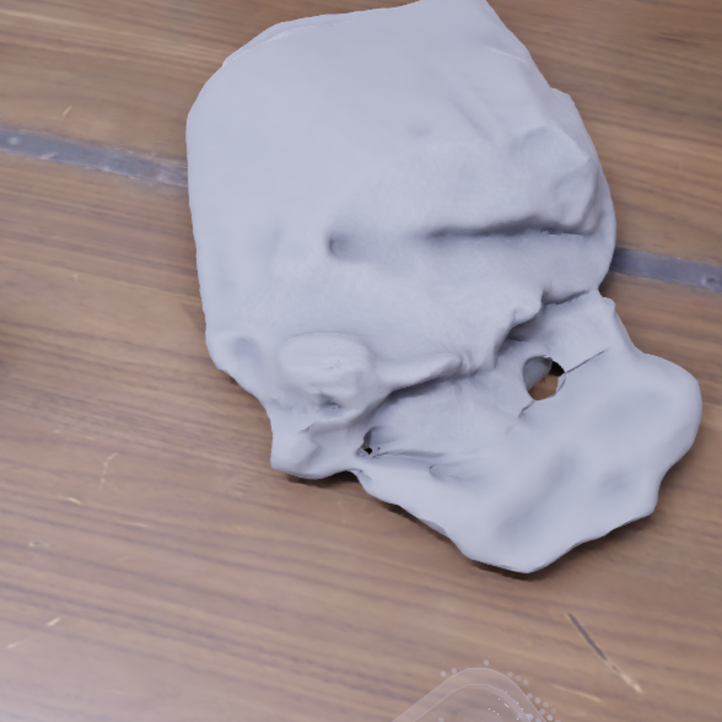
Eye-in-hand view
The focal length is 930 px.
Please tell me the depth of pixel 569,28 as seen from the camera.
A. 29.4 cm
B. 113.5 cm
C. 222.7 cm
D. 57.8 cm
D.
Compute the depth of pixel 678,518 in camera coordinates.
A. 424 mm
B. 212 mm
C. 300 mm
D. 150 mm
A.
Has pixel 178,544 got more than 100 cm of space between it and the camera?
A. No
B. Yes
A.
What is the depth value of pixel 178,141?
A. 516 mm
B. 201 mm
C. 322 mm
A.
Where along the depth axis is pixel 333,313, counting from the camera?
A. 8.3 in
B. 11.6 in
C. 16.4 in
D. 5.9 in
C.
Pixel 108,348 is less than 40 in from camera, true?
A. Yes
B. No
A.
